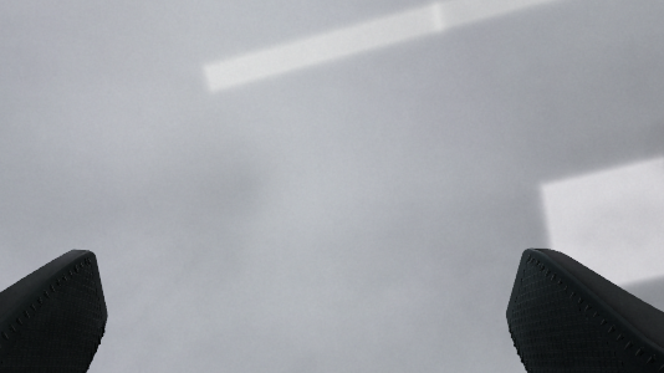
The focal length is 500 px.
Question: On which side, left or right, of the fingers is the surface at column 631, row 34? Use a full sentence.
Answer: To grasp the surface at column 631, row 34, the jaws have to slide right.

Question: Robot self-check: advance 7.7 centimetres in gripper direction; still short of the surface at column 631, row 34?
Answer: Yes.

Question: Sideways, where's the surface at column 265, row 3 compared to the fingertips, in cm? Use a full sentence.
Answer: The lateral offset of the surface at column 265, row 3 from the gripper fingertips is 1.5 centimetres to the left.

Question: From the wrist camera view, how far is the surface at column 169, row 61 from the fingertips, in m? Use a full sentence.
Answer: Distance from the claw tips to the surface at column 169, row 61 is estimated at 0.144 metres.

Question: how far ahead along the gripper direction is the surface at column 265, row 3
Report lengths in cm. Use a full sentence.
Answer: Counting only the direction the gripper points, the surface at column 265, row 3 is ahead of the jaw tips by 13.5 centimetres.

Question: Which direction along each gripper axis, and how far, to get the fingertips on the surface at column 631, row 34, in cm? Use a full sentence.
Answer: The TCP reaches the surface at column 631, row 34 after a tool-frame translation of 14.0 centimetres to the right, 3.9 centimetres up and 12.6 centimetres forward.

